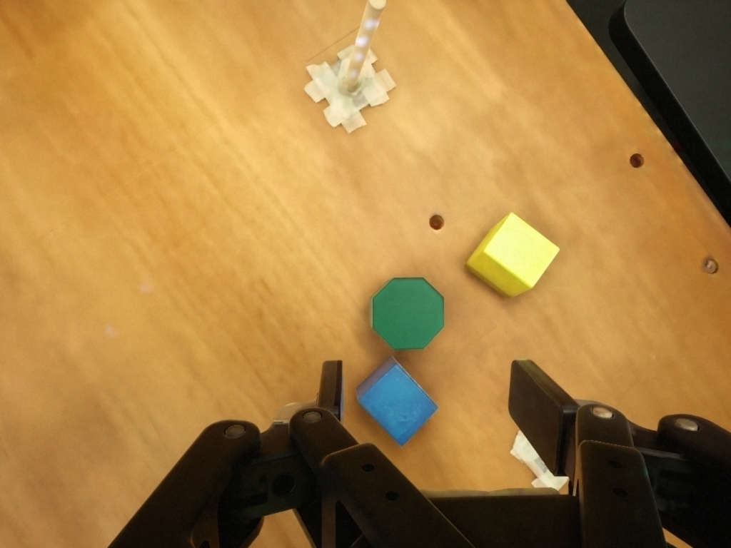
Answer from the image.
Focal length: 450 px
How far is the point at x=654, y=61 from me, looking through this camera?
12.5in.
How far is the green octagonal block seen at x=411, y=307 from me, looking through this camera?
9.2in.
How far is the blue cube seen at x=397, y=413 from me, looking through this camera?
9.3in.
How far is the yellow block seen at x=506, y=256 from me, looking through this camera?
9.6in.
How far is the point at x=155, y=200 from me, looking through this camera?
10.5in.
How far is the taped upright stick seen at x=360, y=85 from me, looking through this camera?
10.7in.
